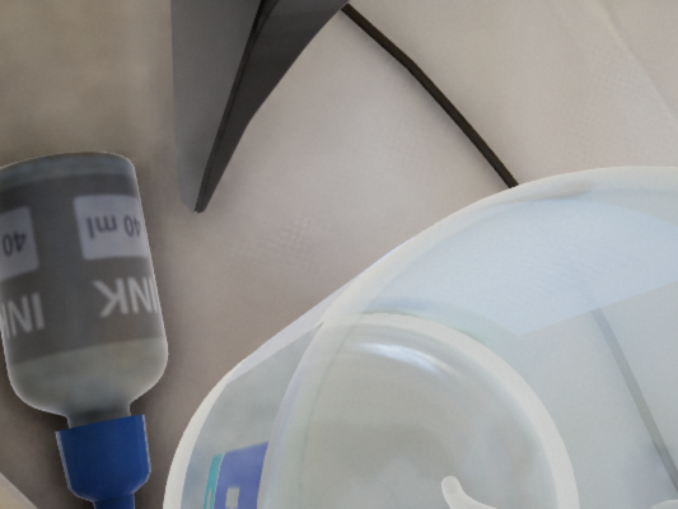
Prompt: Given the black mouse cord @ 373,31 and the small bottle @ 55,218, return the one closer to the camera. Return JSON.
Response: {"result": "small bottle"}

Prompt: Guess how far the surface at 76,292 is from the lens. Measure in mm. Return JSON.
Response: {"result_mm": 255}

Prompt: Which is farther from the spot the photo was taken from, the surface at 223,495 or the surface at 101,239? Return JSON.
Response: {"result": "surface at 101,239"}

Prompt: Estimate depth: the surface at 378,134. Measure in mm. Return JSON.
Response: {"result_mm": 318}

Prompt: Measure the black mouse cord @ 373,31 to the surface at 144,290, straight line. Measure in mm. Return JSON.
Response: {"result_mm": 103}

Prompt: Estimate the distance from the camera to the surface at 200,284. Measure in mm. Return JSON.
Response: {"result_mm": 298}

